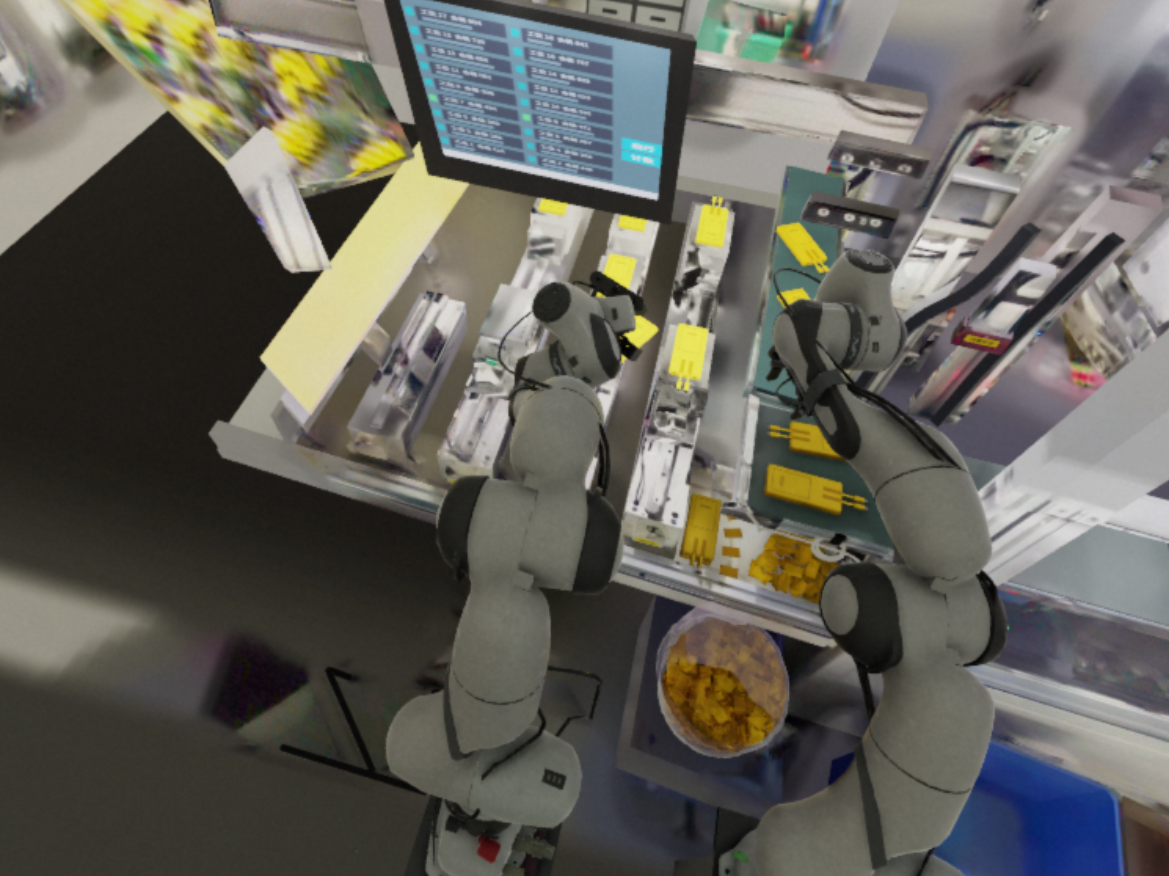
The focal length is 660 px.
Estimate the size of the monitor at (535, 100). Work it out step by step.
True span ≈ 59.8 cm
Opposite edges: (401, 73), (684, 130)
Apparent span = √((684 − 401)² + (130 − 73)²) = 289 px
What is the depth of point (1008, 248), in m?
1.047
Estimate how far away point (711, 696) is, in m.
1.370
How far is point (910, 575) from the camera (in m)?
0.763
